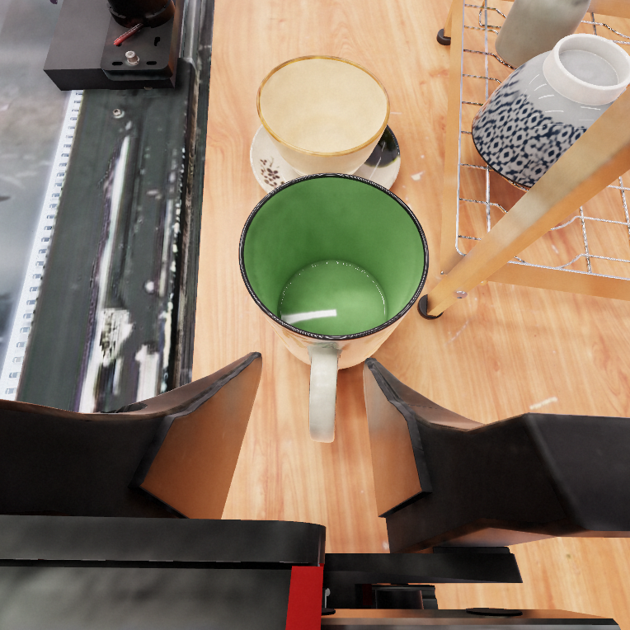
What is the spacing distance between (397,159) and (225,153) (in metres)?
0.183

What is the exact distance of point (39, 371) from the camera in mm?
257

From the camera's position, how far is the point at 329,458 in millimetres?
218

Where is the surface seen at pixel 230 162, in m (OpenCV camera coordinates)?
(-0.083, -0.163, 0.316)

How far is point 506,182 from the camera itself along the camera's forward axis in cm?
28.7

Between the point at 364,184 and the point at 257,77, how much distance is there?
0.296 m

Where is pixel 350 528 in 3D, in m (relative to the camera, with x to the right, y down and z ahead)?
(0.030, 0.157, 0.202)

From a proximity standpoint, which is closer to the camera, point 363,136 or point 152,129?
point 363,136

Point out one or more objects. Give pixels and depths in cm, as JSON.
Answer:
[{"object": "cream bowl", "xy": [341, 129], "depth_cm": 29.4}, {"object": "grey mug", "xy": [539, 21], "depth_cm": 23.4}, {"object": "container", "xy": [347, 261], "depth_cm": 25.7}]

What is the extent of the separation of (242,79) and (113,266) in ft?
0.875

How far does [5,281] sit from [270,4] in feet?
1.509

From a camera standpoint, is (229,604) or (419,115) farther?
(419,115)

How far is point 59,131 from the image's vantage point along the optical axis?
340 mm

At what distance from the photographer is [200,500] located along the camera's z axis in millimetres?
90

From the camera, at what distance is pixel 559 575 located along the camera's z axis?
0.591 ft

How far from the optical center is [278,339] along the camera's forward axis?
0.251m

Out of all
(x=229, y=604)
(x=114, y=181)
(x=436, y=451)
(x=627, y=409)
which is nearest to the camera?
(x=229, y=604)

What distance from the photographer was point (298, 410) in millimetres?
231
